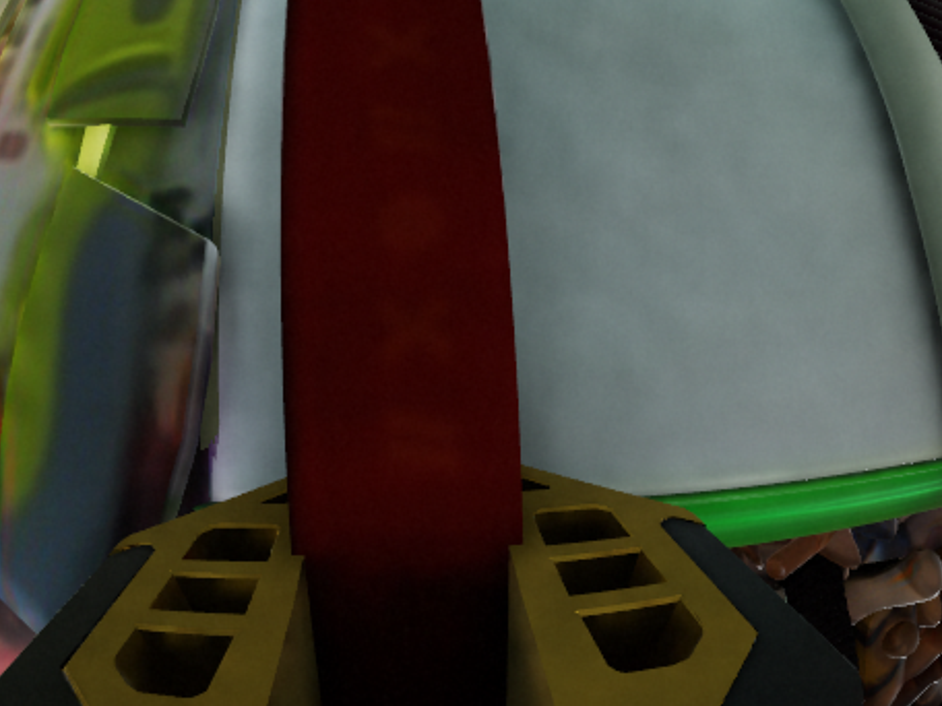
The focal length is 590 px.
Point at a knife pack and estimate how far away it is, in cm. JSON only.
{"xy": [40, 362], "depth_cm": 10.4}
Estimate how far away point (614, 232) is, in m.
0.132
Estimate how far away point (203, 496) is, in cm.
11.7
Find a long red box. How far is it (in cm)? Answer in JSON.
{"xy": [385, 626], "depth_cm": 6.4}
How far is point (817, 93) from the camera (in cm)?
14.7
